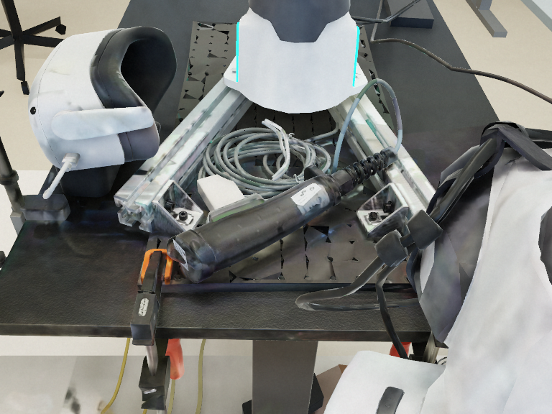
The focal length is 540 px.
real length of the headgear, in centimetres?
Answer: 18.4 centimetres
Where along the depth axis is the dark cylinder, counting from the camera, in centimetres?
Answer: 51.8 centimetres
